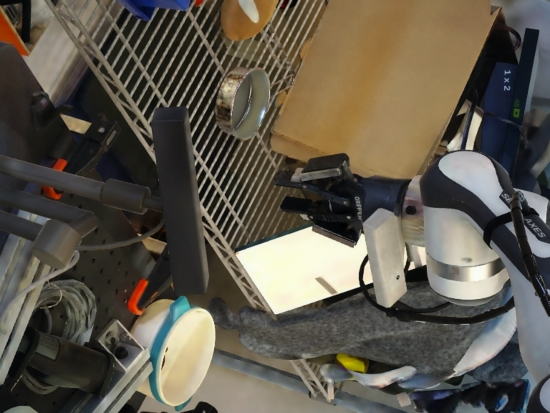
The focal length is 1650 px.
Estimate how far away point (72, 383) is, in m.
1.856
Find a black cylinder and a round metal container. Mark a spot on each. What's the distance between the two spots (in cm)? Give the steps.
Black cylinder: at (59, 362), depth ≈ 180.7 cm
Round metal container: at (246, 89), depth ≈ 219.1 cm
Gap across the image ≈ 38.1 cm
Depth gap = 219.1 - 180.7 = 38.4 cm
Straight-line distance = sqrt(gap across the image^2 + depth gap^2) = sqrt(38.1^2 + 38.4^2) = 54.1 cm
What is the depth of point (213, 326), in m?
2.074
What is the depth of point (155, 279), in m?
1.982
